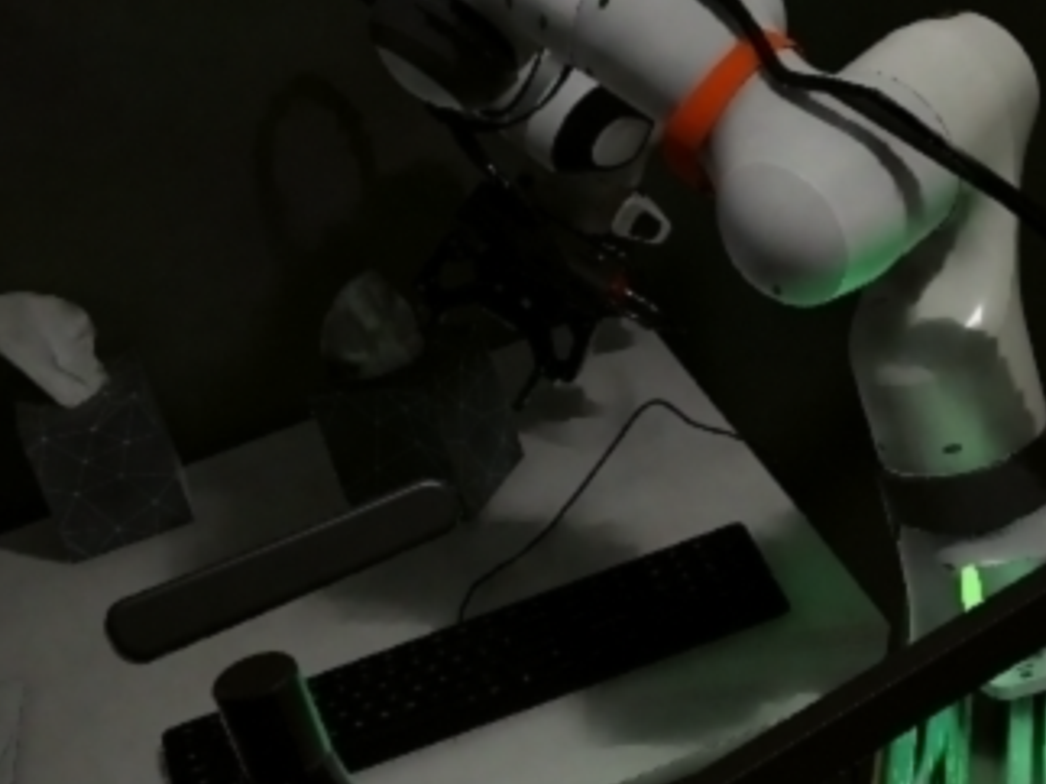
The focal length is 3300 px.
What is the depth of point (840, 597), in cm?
234.0
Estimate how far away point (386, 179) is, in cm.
283.2
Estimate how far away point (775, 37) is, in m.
1.949
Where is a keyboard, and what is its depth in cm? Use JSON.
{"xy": [707, 588], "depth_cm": 237.8}
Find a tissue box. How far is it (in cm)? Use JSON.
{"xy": [111, 503], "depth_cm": 272.6}
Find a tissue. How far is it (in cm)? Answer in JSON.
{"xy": [361, 338], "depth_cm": 257.5}
